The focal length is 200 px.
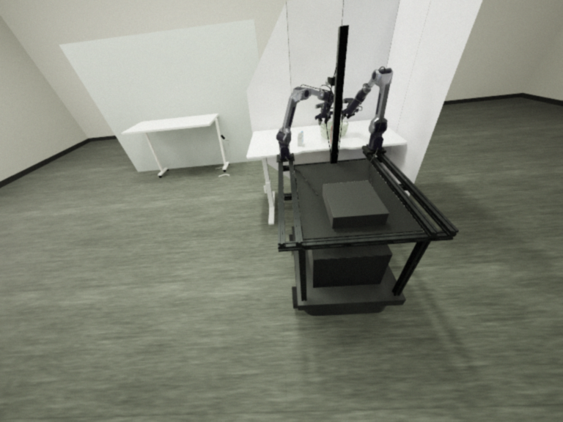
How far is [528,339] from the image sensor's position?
1100 millimetres

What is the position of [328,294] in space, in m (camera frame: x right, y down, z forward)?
(0.269, 0.485, 1.151)

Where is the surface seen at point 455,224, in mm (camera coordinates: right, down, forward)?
(1556, 121, 1779)

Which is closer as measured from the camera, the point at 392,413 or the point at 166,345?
the point at 392,413

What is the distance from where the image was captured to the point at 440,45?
108.7cm

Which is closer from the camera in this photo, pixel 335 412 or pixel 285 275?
pixel 335 412

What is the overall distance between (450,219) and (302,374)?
1.815 metres

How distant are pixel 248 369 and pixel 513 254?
6.722 feet

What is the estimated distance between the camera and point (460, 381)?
0.998m

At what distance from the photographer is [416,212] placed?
0.872 metres

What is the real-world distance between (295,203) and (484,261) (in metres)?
1.569

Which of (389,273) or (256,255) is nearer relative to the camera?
(389,273)

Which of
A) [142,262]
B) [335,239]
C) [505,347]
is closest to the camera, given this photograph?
[335,239]

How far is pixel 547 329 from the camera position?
112.8 cm

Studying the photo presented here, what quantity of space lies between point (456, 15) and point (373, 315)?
1.678 meters

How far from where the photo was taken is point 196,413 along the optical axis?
1.000 meters

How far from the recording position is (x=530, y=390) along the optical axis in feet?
3.123

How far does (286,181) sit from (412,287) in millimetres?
1755

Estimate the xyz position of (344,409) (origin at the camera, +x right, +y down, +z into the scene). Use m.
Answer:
(0.302, 0.960, 0.960)

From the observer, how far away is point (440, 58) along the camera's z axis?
3.603 ft

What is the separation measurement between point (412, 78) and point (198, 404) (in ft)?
7.638

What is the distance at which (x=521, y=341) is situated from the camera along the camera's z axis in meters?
1.096

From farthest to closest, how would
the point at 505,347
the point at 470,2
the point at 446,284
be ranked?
the point at 446,284, the point at 505,347, the point at 470,2
